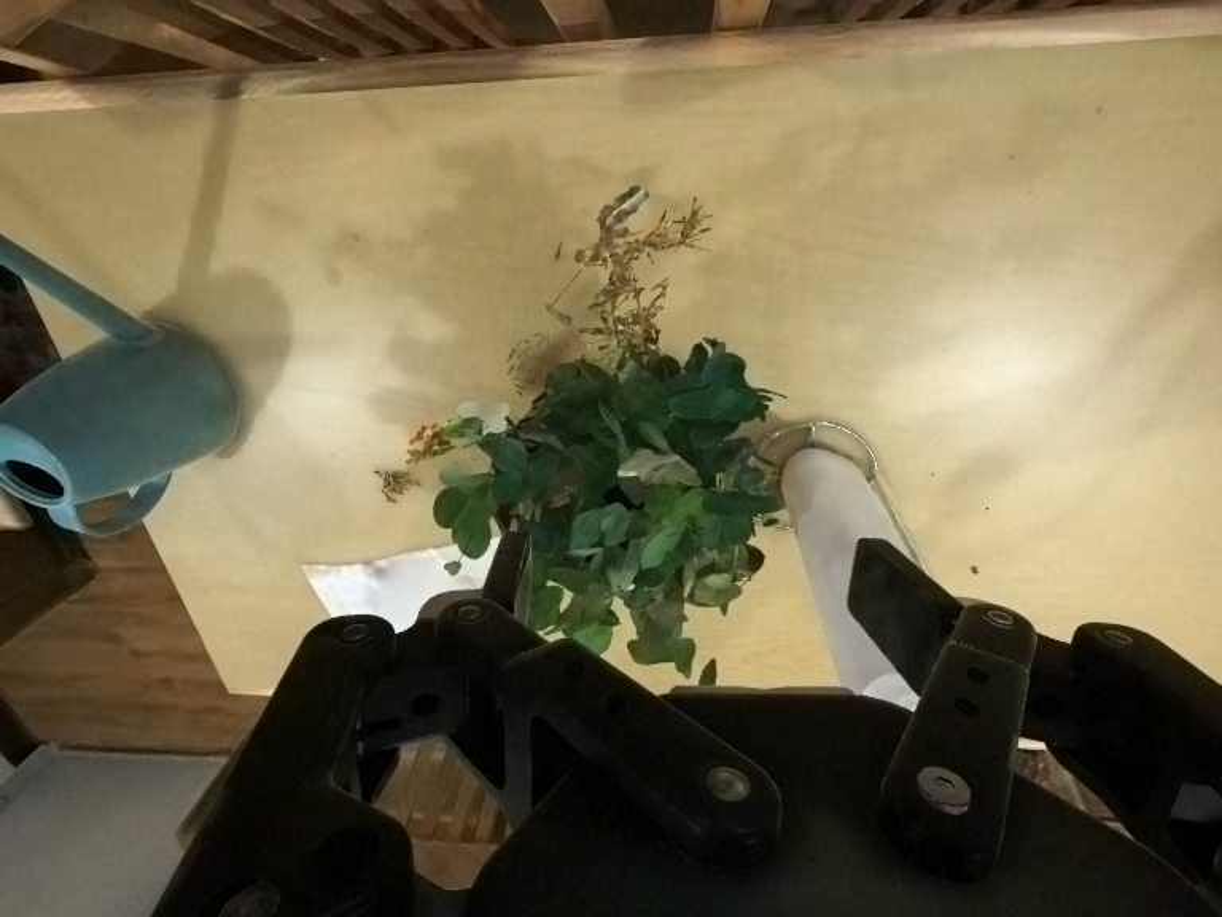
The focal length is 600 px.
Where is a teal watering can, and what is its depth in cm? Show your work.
Position in the image: (155, 382)
Edges: (28, 501), (128, 313)
Apparent span = √((128 - 28)² + (501 - 313)²) = 213 px
True span ≈ 17.9 cm
Depth = focal length · true span / apparent span = 600 · 17.9 / 213 = 50.4 cm
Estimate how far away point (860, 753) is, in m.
0.082
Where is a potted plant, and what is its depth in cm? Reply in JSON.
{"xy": [681, 513], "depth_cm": 37.5}
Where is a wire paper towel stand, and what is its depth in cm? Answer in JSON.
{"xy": [844, 429], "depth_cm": 56.0}
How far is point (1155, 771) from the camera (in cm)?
10.3
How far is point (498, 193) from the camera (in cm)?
50.2
